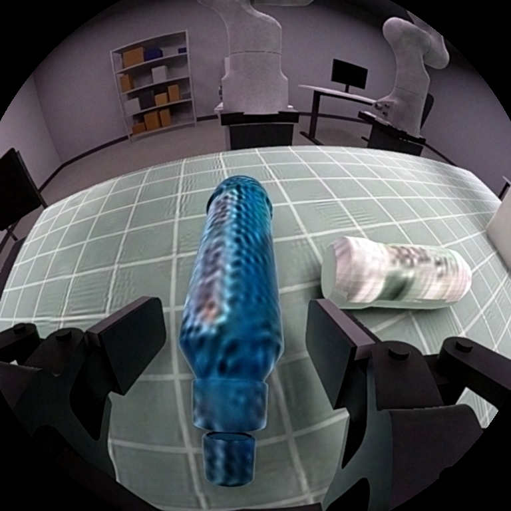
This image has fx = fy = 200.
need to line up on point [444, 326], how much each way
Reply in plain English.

Centering the claw on point [444, 326] means moving it 0.144 m right and 0.025 m down.

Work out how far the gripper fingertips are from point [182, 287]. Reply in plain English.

Right now, point [182, 287] is 0.055 m from the gripper tips.

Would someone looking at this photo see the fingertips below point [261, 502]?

No.

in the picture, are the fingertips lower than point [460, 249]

Yes.

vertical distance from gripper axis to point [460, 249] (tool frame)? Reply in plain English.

In the wrist camera image, the vertical offset of point [460, 249] from the gripper's pointing line is 0.026 m up.

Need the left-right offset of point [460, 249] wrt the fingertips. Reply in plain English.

Measured left/right from the fingertips, point [460, 249] sits 0.234 m right.

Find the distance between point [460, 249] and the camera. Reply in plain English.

The camera is separated from point [460, 249] by 0.136 m.

